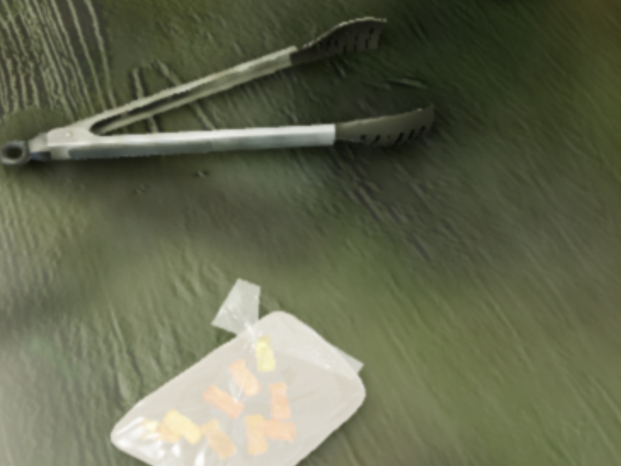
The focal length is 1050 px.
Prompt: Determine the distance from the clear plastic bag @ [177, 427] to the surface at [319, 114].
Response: around 30.6 cm

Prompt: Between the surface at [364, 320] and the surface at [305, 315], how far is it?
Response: around 4.2 cm

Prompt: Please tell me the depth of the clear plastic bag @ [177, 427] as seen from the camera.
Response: around 64.1 cm

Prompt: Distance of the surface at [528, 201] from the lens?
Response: around 81.2 cm

